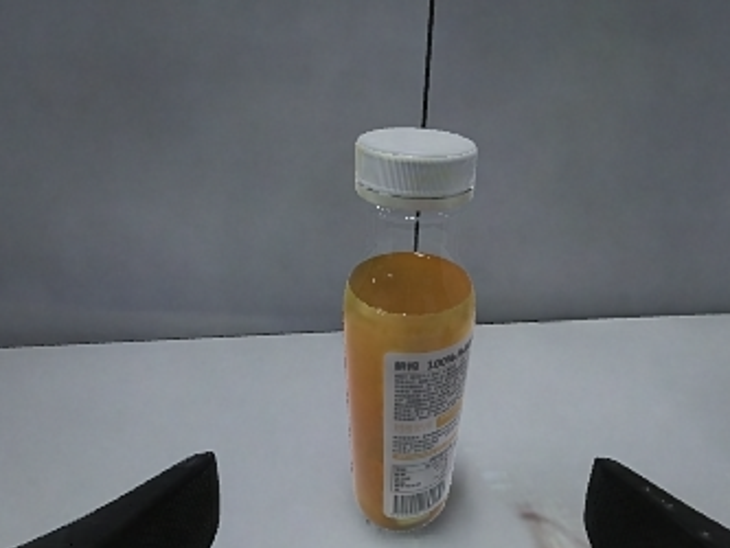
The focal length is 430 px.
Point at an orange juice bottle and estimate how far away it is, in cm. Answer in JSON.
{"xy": [435, 312], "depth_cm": 14.6}
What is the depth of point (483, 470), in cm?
25.6
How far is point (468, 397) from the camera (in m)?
0.305
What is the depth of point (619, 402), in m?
0.310
